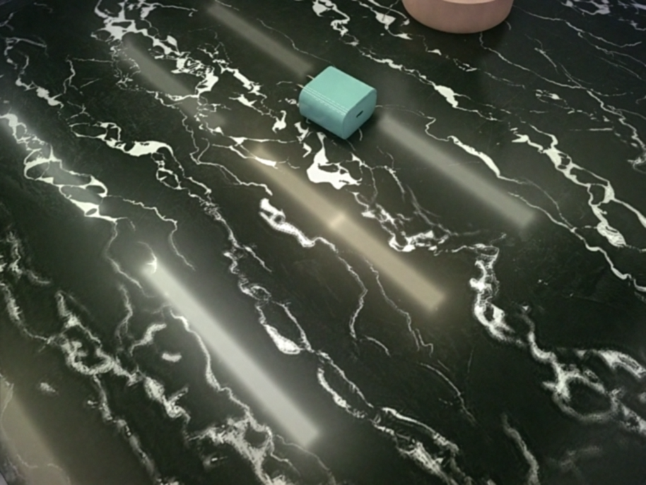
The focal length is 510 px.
Operator: How far does the camera sit from point (485, 67)?
Robot: 42.5 centimeters.
Operator: how far point (144, 341) from the teal usb charger at (325, 100)
Robot: 20.6 centimeters.
Operator: How far would I have to move to get from point (81, 319) to point (395, 160) in a straight line?
Robot: 23.6 centimeters.
Operator: How far is point (534, 257) from where the picture was taken?
Robot: 32.7 centimeters.
Operator: Between point (81, 319) and point (395, 160), what's closest to the camera?
Robot: Point (81, 319).
Operator: Is the teal usb charger at (325, 100) nearer than 20 centimeters to the camera or not? Return a boolean.
Robot: False
Operator: Is distance camera to point (144, 341) smaller than 60 centimeters? Return a boolean.
Robot: True
Operator: Depth check: which is nearer the camera, point (262, 35) or point (426, 135)?
Robot: Point (426, 135).
